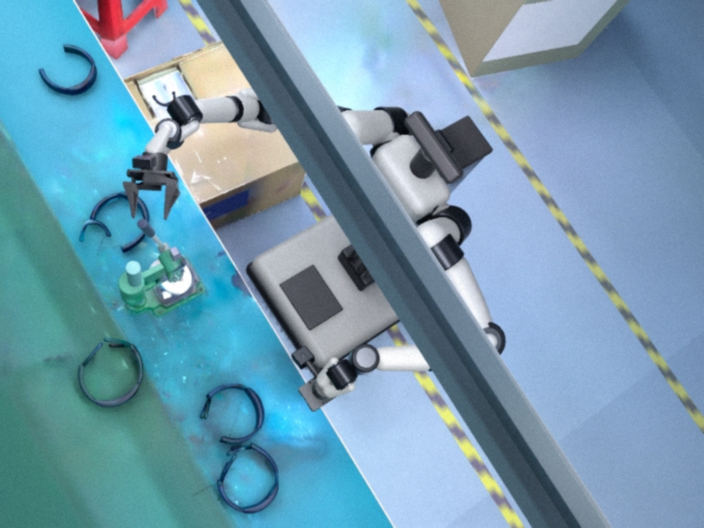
Find the depth of the spot at (220,53).
(A) 5.81 m
(B) 2.78 m
(B)
Identify whichever of the spot at (490,506) and the green hand press at (153,282) lies farther from the camera.
(A) the spot at (490,506)
(B) the green hand press at (153,282)
(A)
Tell me the distance from the viewpoint to the dark blue open ring at (225,439).
(A) 1.88 m
(B) 2.93 m
(A)
Would the spot at (244,93) be more than 0.7 m from the camera in this shot?
(A) No
(B) Yes
(B)
Tell me how far into the scene the spot at (330,431) sits, measured from the camera.
(A) 3.06 m
(B) 1.31 m
(C) 2.00 m
(C)
does the spot at (80,436) exceed 3.7 m in distance from the camera
(A) No
(B) Yes
(A)
Depth to the spot at (162,108), please.
(A) 2.70 m
(B) 0.62 m
(C) 1.29 m
(D) 0.30 m
(A)
Give the depth of the spot at (489,517) relative to the camera.
(A) 5.41 m
(B) 2.78 m
(B)
